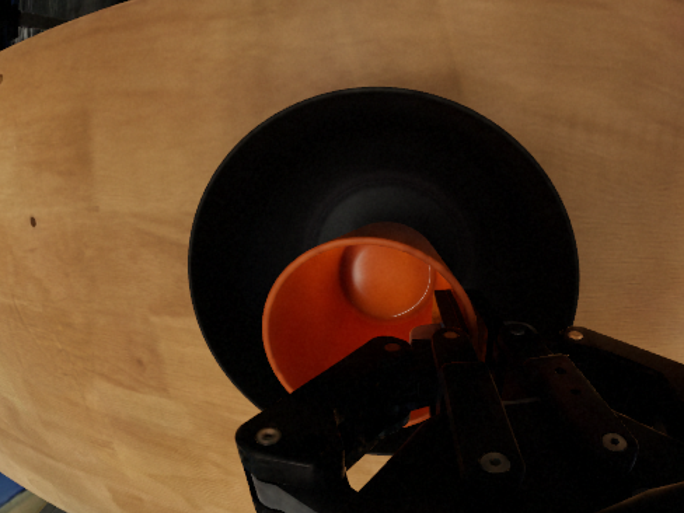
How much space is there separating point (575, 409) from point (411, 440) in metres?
0.04

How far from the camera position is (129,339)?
0.29 meters

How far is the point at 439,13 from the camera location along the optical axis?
7.22 inches

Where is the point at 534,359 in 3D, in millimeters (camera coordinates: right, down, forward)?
(49, 27, 95)

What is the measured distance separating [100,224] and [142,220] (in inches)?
1.66

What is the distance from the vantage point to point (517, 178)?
0.536ft

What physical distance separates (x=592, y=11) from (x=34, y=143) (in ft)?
1.30

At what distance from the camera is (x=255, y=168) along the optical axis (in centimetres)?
18.4

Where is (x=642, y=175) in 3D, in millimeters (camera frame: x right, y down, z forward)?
(169, -45, 185)

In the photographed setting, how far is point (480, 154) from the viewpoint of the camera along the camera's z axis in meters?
0.17

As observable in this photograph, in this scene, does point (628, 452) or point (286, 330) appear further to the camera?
point (286, 330)

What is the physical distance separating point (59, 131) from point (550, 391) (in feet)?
1.09

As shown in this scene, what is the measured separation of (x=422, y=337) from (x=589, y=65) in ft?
0.56

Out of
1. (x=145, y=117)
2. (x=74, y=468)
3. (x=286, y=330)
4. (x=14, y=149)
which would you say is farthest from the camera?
(x=74, y=468)

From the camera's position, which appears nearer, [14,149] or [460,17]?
[460,17]

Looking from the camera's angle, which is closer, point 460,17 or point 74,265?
point 460,17

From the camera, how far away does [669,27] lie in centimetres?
15.5

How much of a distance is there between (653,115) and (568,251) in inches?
4.59

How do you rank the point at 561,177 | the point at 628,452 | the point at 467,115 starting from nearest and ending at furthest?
the point at 628,452
the point at 467,115
the point at 561,177

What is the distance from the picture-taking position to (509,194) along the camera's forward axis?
178 mm

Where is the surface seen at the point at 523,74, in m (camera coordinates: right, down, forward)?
(0.094, -0.095, 0.185)

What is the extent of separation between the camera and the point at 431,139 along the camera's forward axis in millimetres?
183

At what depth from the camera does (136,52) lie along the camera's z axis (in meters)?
0.22
